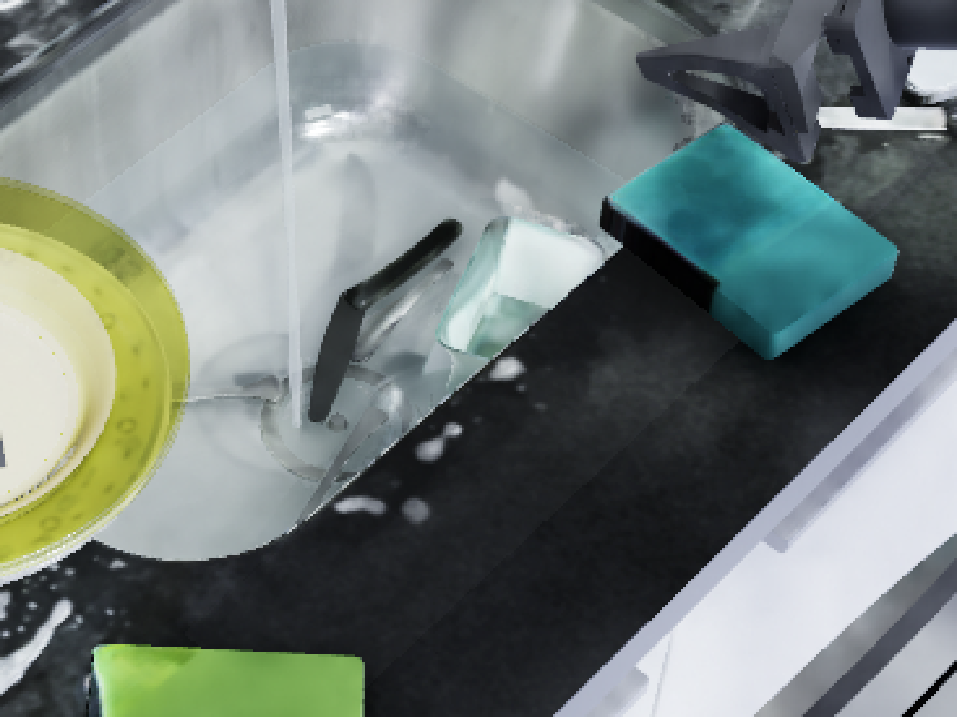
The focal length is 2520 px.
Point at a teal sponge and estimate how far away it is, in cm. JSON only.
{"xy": [679, 209], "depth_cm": 119.0}
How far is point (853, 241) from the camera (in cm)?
117.6
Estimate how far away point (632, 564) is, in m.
1.084
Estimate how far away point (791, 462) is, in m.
1.118
